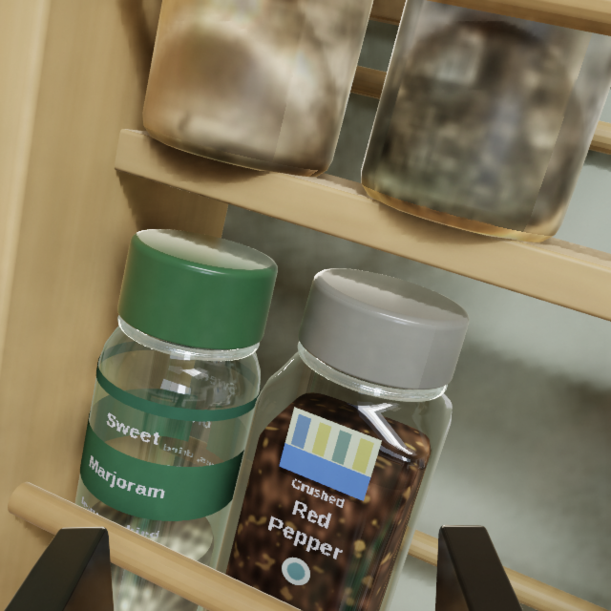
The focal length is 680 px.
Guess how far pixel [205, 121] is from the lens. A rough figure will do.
The camera is 14 centimetres from pixel [205, 121].
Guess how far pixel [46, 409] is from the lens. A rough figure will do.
The camera is 16 centimetres from pixel [46, 409].
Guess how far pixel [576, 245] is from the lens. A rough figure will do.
The camera is 15 centimetres from pixel [576, 245].
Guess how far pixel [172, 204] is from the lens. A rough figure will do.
The camera is 19 centimetres from pixel [172, 204].
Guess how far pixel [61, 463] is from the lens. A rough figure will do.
The camera is 18 centimetres from pixel [61, 463].
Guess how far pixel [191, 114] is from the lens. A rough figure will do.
The camera is 14 centimetres from pixel [191, 114].
